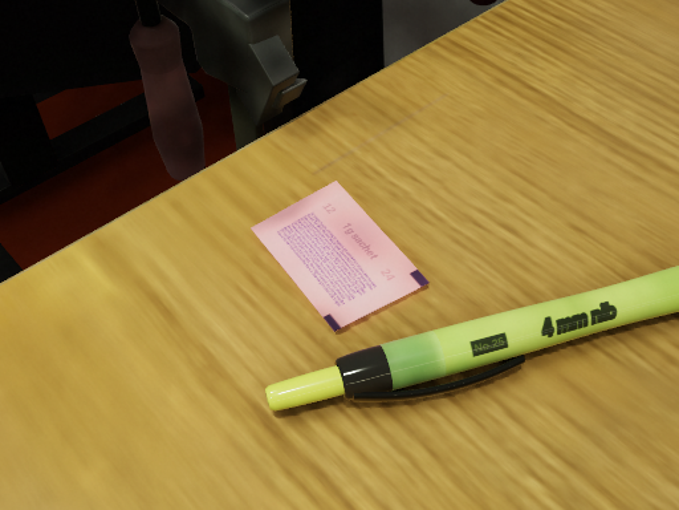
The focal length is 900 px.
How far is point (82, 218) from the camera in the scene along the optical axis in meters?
1.427

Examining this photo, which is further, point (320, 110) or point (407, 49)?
point (407, 49)

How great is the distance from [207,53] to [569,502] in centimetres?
20.8

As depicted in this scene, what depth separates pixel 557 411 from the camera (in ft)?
0.807

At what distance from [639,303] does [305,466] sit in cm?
10.5

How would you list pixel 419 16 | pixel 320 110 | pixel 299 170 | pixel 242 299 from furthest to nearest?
pixel 419 16 > pixel 320 110 > pixel 299 170 > pixel 242 299

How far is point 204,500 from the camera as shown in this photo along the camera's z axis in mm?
234

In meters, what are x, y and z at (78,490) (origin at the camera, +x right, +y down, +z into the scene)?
(-0.069, 0.062, 0.238)

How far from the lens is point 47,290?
0.939 ft

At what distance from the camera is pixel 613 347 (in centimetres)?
25.9

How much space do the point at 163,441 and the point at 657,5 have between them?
269 millimetres

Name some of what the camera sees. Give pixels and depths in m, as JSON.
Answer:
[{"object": "pink rectangle", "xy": [333, 235], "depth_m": 0.291}, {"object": "yellow-green pen", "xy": [434, 348], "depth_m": 0.246}]

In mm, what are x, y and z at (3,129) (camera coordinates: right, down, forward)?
(-492, -183, 1315)

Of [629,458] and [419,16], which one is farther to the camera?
[419,16]

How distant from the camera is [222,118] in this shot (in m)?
1.582

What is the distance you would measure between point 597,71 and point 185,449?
0.214 meters

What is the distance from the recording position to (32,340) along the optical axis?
0.273m

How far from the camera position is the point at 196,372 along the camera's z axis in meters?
0.261
